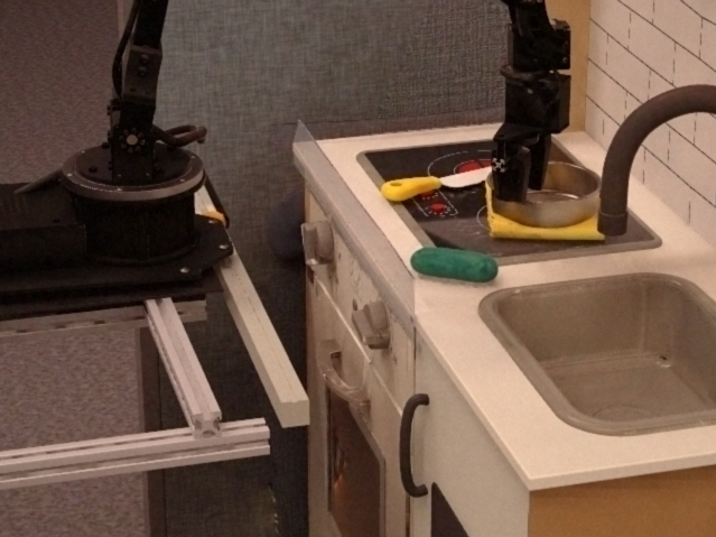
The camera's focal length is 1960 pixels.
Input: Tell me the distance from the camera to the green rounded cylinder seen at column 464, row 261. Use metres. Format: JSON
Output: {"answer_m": 1.55}
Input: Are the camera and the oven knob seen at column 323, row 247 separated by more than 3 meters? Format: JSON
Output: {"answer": false}
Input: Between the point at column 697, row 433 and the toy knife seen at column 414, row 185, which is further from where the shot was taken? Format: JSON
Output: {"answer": "toy knife seen at column 414, row 185"}
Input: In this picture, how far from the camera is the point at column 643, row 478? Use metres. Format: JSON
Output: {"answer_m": 1.32}
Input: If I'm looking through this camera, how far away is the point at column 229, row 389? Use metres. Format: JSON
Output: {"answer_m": 2.04}
